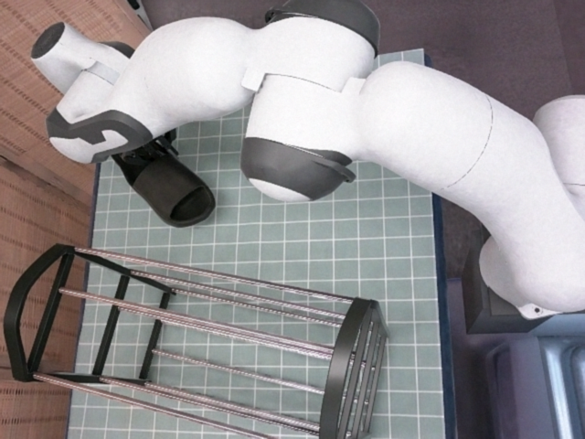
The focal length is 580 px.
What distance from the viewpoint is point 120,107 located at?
67.3cm

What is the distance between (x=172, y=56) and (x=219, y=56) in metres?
0.053

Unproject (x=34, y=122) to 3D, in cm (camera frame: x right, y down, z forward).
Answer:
(-56.9, -21.4, 127.8)

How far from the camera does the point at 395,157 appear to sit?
21.11 inches

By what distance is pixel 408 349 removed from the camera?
1001mm

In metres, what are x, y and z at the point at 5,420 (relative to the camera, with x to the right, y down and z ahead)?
(-0.519, 0.363, 1.051)

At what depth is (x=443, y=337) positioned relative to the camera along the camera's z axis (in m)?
0.995

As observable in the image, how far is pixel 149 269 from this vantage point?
3.775ft

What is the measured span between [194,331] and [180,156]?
0.364 meters

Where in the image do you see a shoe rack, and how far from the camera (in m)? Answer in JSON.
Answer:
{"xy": [343, 357], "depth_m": 0.622}

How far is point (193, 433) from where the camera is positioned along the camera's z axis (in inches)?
40.90

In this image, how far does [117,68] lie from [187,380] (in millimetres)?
570

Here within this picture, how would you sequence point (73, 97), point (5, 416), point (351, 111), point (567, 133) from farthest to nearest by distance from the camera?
point (5, 416)
point (73, 97)
point (567, 133)
point (351, 111)

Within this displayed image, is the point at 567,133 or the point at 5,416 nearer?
the point at 567,133

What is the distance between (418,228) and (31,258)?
80.2 centimetres

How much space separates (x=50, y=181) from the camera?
4.498ft

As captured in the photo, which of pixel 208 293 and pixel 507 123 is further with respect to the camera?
pixel 208 293

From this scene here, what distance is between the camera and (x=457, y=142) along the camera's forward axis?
1.722 feet
